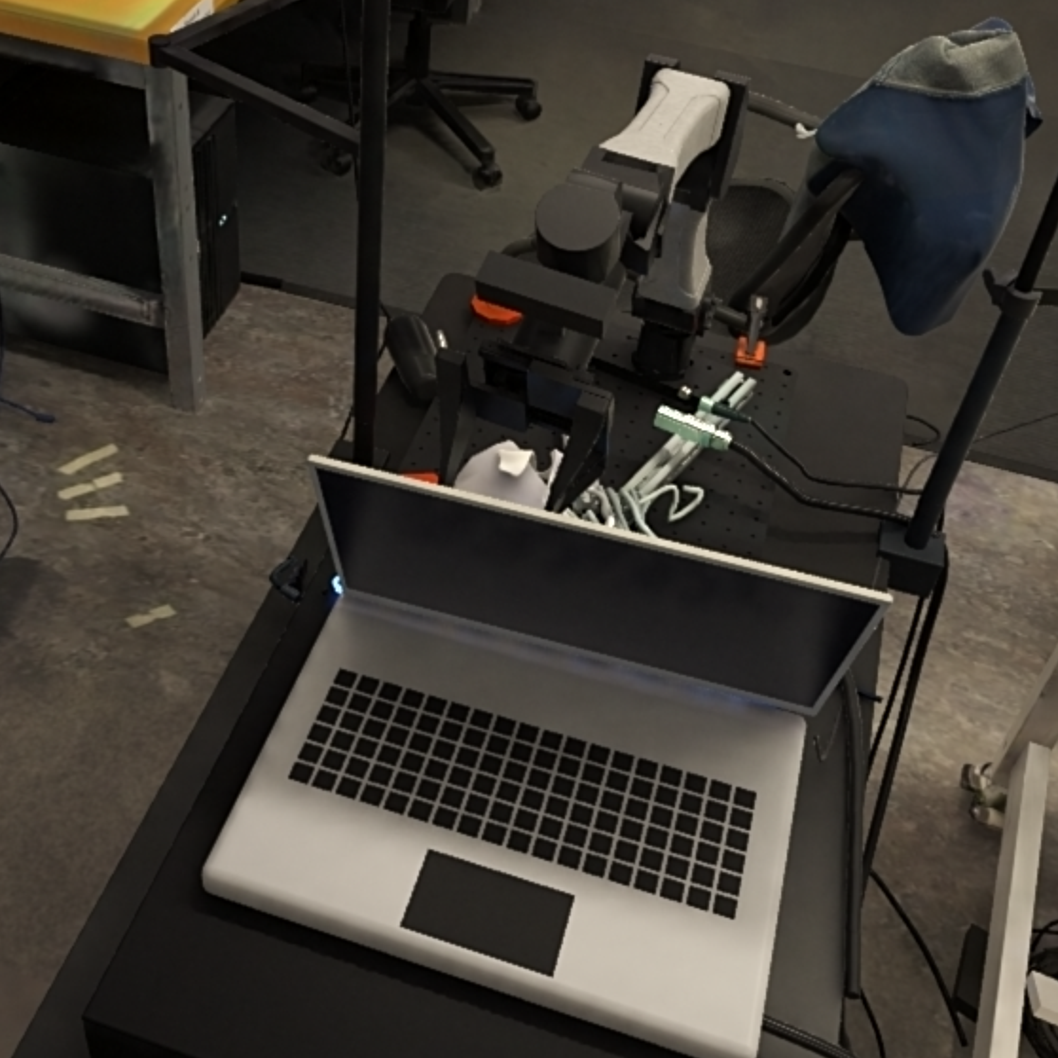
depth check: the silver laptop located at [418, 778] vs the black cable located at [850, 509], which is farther black cable
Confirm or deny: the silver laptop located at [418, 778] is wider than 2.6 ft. No.
